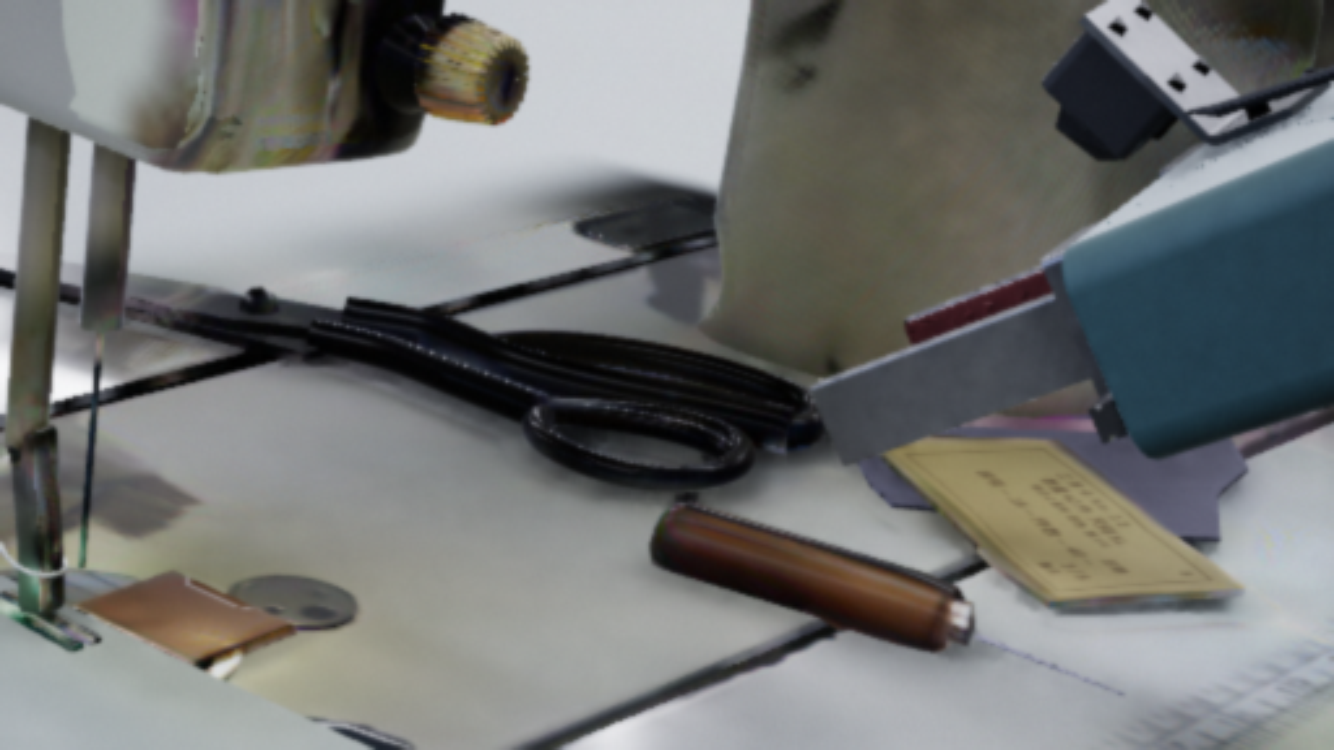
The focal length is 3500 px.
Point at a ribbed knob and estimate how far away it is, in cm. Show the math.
Position in the image: (488, 84)
Endpoints: (416, 59), (526, 81)
Apparent size = √((526 - 416)² + (81 - 59)²) = 112 px
Physical size ≈ 2.0 cm
Distance from the camera = focal length · physical size / apparent size = 3500 · 2.0 / 112 = 62.5 cm
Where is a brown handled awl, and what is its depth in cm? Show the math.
Position in the image: (712, 548)
Endpoints: (880, 640), (903, 565)
Apparent size = √((903 - 880)² + (640 - 565)²) = 78 px
Physical size ≈ 1.6 cm
Distance from the camera = focal length · physical size / apparent size = 3500 · 1.6 / 78 = 71.8 cm
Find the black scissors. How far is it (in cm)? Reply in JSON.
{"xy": [749, 399], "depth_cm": 81.6}
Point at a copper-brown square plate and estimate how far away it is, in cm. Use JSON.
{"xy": [149, 605], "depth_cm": 68.1}
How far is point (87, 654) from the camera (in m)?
0.656
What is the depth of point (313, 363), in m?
0.835
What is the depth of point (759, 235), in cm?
88.0
